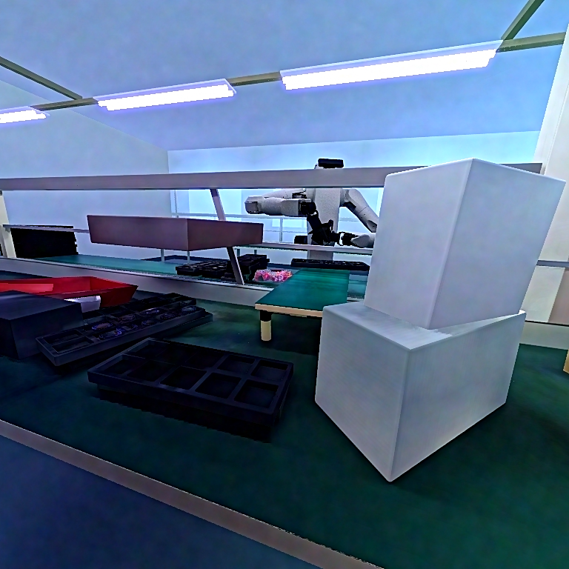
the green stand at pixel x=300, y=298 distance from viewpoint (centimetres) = 68.2
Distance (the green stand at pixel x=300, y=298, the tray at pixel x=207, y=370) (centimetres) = 31.5
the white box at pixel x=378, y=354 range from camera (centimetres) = 33.2
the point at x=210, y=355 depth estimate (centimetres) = 55.2
